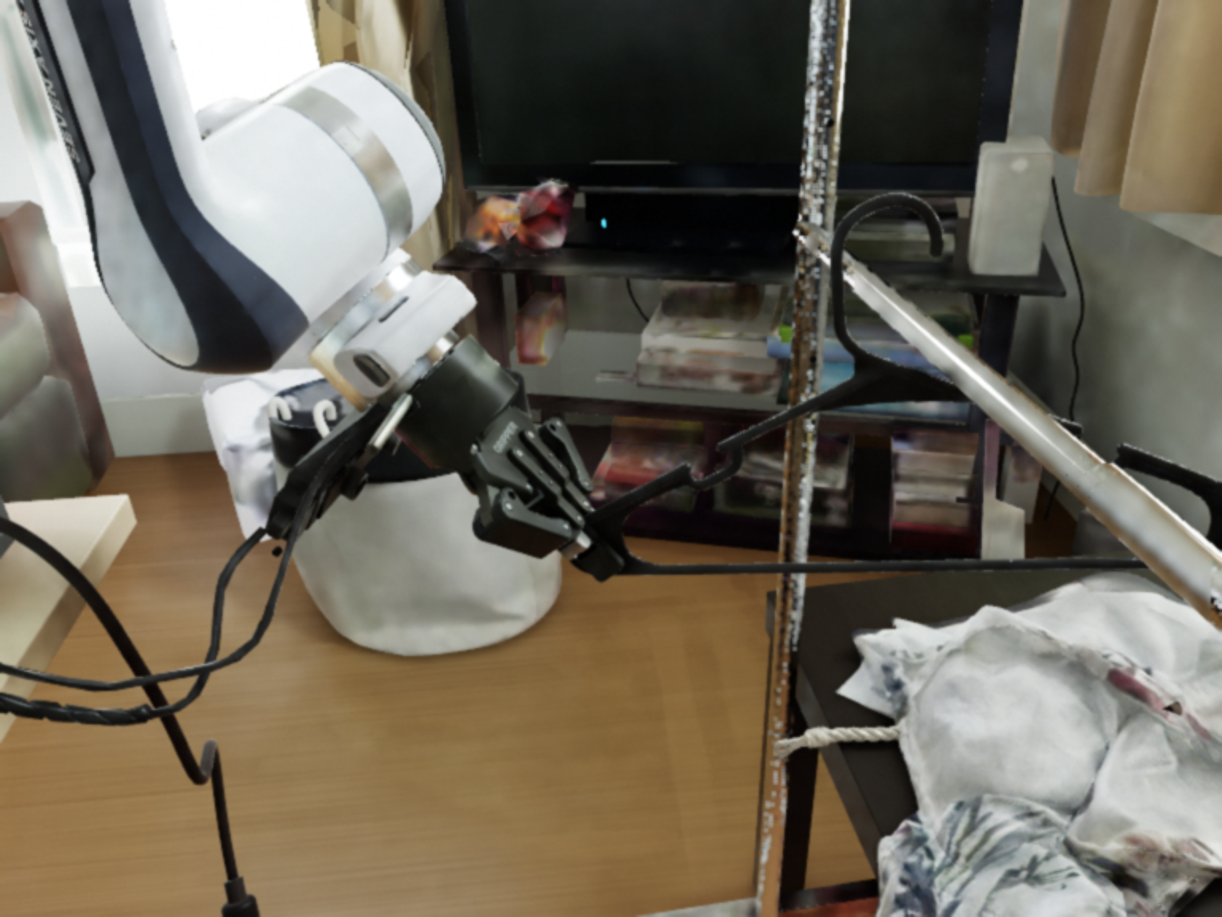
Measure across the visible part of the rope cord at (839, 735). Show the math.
True size ≈ 10.8 cm
Edges: (775, 745), (901, 727)
Apparent size = √((901 − 775)² + (745 − 727)²) = 127 px
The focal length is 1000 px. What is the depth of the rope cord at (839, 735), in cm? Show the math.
Distance = focal length × true size / apparent size = 1000 × 10.8 / 127 = 85.0 cm
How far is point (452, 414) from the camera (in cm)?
58.7
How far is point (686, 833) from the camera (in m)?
1.344
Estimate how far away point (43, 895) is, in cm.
129.9
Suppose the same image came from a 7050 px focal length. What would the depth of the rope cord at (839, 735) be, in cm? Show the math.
Distance = focal length × true size / apparent size = 7050 × 10.8 / 127 = 599.5 cm
